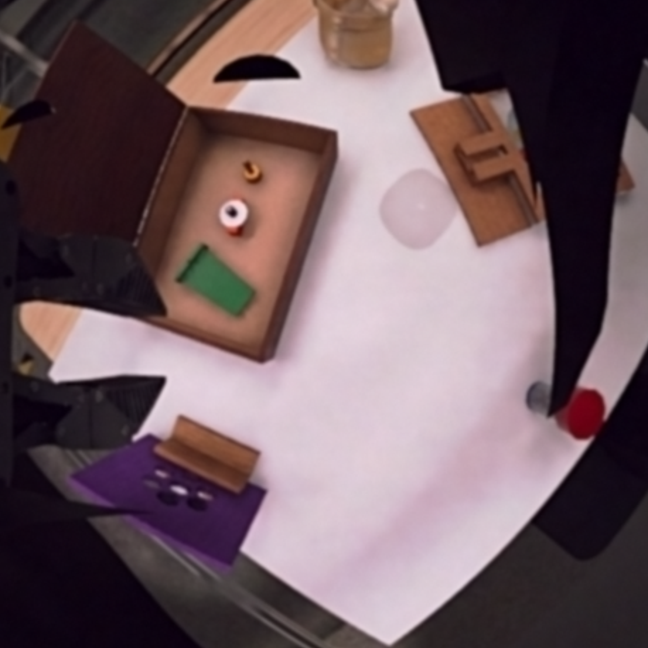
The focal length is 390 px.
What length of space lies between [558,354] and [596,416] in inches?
12.12

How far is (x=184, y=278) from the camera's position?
0.32 m

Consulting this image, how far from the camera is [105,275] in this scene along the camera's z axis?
13.4 centimetres

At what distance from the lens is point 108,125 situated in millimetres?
222

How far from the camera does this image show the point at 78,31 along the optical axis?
0.545ft

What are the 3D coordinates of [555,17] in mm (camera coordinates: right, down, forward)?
(10, -12, 10)

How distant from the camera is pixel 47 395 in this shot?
95mm

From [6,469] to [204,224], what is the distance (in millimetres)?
300

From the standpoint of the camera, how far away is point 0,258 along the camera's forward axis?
62 millimetres

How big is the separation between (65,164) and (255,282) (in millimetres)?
183

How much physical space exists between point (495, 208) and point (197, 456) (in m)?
0.35

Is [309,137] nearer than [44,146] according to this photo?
No

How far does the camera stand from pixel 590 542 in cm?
63.1

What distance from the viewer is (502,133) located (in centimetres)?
30.2

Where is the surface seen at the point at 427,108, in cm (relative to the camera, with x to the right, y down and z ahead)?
(10.5, -20.7, 32.5)

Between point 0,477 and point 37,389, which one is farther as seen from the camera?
point 37,389

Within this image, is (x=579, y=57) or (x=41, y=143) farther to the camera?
(x=41, y=143)
